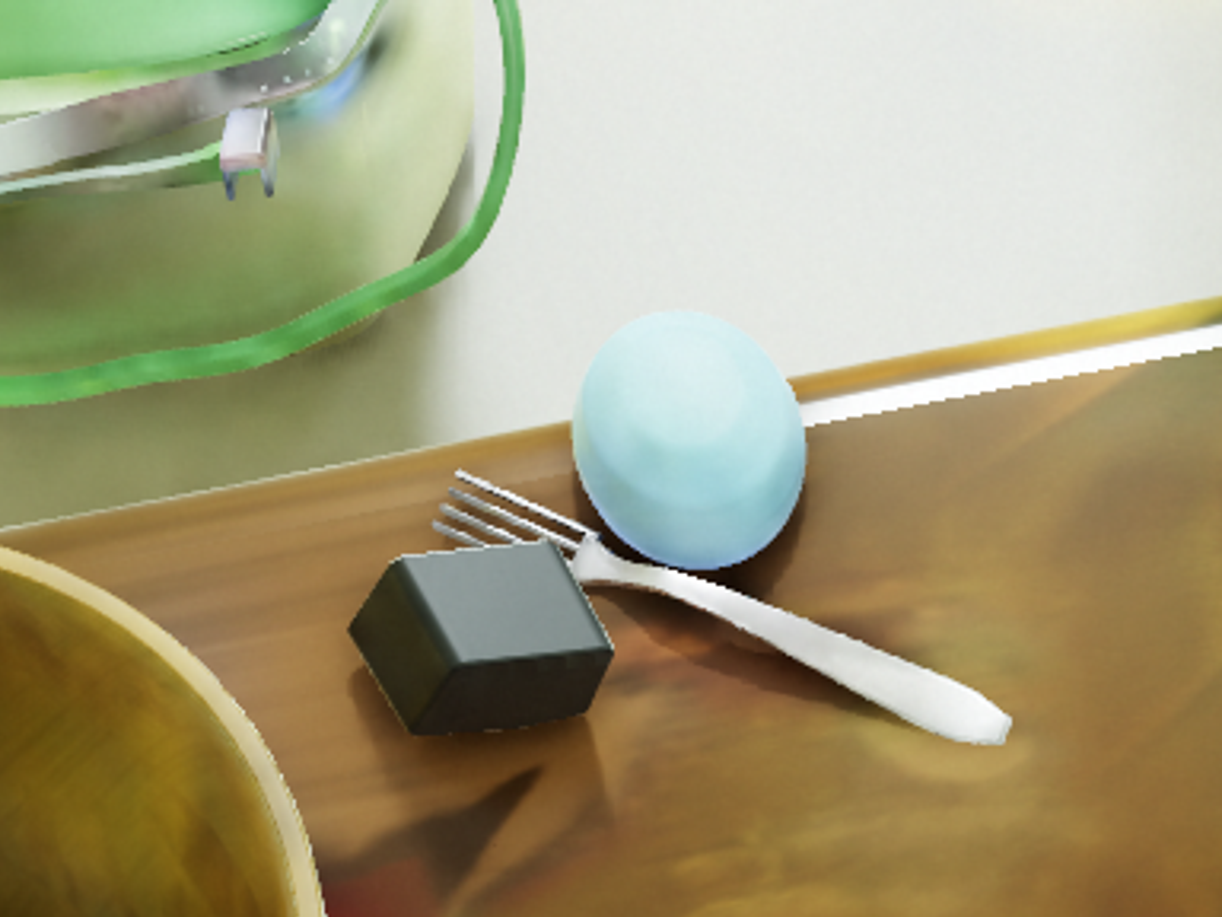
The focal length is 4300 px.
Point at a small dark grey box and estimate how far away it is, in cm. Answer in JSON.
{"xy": [434, 663], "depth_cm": 122.7}
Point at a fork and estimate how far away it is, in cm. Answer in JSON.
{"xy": [889, 689], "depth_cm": 126.6}
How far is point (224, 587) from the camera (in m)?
1.287
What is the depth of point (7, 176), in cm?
133.0
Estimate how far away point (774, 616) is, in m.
1.267
